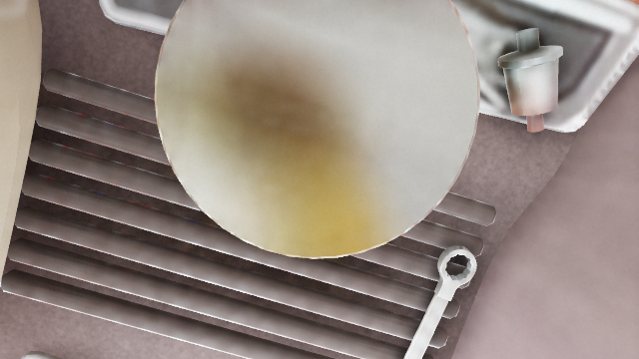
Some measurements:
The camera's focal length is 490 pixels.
In camera coordinates, the surface at (313, 59) has a depth of 14.7 centimetres.
The camera is separated from the silver wrench at (443, 287) by 27.3 centimetres.
Of the two, the surface at (409, 129) and the small filter at (538, 98), the one nearest the camera is the surface at (409, 129).
The 3D distance between the silver wrench at (443, 287) and the surface at (491, 75) comes to 11.9 centimetres.
